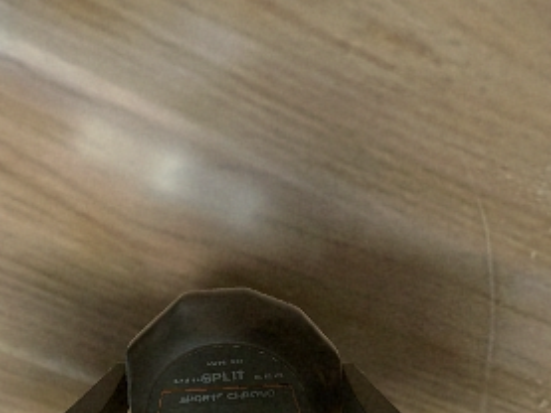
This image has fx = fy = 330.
**Nearer to camera: pixel 544,294, or pixel 134,187?**
Pixel 134,187.

**At what distance from the camera does pixel 66,70 appear? A rough figure will do.**
11 cm.

**Tell me the distance from the viewpoint to pixel 189,102. A rough figure will do.**
11 cm.

**How far is pixel 158,30 located from pixel 319,308? A rough figure will do.**
12 cm.

**Checking: how far is pixel 544,294 from pixel 66,70? A rough figure will do.**
20 cm.

**Estimate the distance between the camera and pixel 94,100. A rough figure will do.**
11 cm.

**how far away is pixel 319,308 from the camera in this shot
A rough figure will do.**
13 cm.

